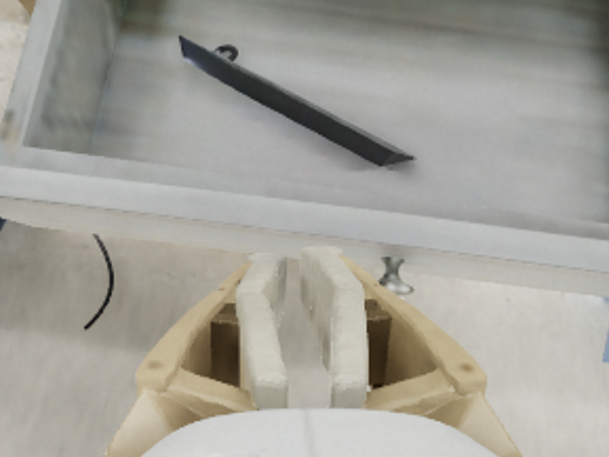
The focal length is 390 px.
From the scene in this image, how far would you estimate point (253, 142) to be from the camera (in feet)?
1.139

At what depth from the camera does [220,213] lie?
0.700ft

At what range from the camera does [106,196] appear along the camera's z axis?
0.684 feet

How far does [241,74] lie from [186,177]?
0.414ft

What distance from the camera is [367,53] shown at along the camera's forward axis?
1.224ft

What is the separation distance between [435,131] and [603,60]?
0.192m

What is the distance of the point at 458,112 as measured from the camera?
0.373 metres

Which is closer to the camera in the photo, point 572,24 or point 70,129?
point 70,129

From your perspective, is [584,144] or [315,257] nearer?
[315,257]

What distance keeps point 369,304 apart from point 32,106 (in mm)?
256

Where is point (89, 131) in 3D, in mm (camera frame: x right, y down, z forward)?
(-188, -85, 324)

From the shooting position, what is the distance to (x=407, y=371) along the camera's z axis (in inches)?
4.50

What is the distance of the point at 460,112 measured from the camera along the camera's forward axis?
1.226 feet

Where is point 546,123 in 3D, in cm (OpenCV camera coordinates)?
(22.6, -10.1, 38.1)

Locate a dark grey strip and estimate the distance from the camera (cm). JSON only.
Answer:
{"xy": [279, 102], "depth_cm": 33.4}

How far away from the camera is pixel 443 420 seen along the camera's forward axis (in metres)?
0.083

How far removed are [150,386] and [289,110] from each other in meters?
0.293

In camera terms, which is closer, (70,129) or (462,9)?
(70,129)
